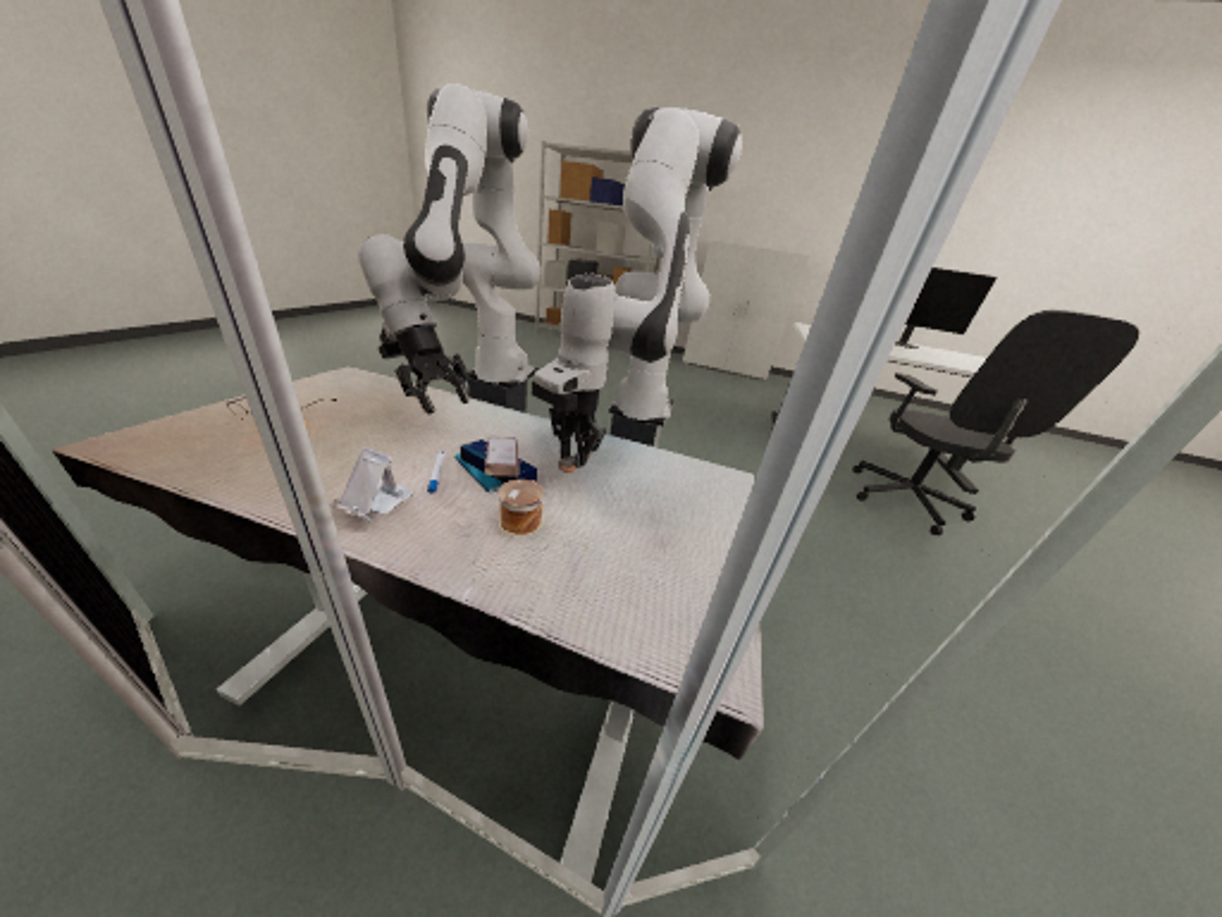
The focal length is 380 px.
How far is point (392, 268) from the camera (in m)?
0.723
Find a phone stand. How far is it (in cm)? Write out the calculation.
Position in the image: (373, 474)
Opposite edges: (360, 518), (390, 468)
Span in pixels = √((390 − 360)² + (518 − 468)²) = 58 px
Actual span ≈ 9.3 cm
Depth = focal length × actual span ÷ span in pixels = 380 × 9.3 ÷ 58 = 60.9 cm
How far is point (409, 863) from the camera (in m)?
0.773
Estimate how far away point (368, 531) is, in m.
0.626
